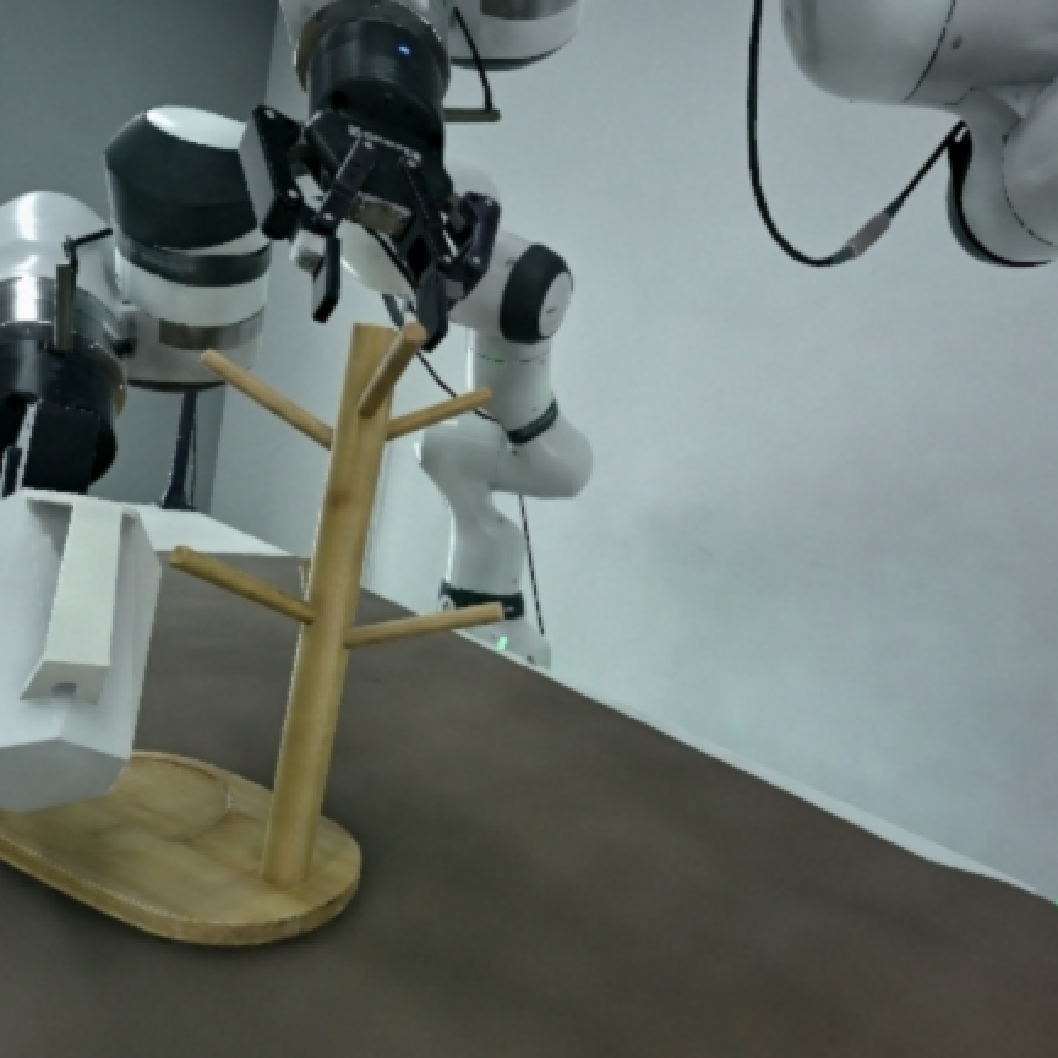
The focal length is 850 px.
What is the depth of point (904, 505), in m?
1.255
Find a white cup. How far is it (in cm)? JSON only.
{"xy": [6, 728], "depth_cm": 29.5}
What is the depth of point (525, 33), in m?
0.529
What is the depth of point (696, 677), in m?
1.514
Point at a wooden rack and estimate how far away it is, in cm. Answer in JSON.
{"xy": [248, 853], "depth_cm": 44.8}
